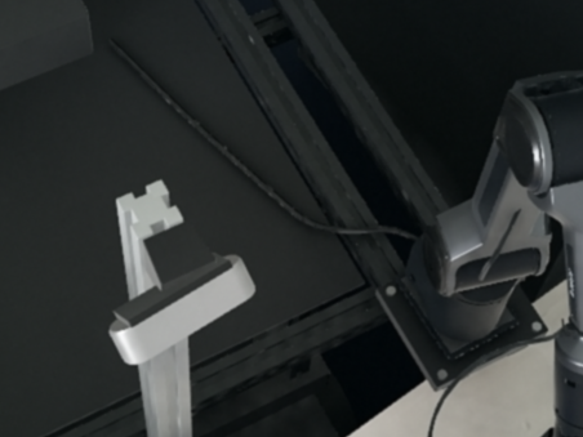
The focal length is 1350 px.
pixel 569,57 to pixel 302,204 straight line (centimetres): 47
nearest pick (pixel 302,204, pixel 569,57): pixel 302,204
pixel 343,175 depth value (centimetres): 134
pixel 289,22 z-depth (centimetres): 145
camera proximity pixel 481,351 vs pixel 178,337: pixel 178,337
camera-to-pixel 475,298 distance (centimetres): 116
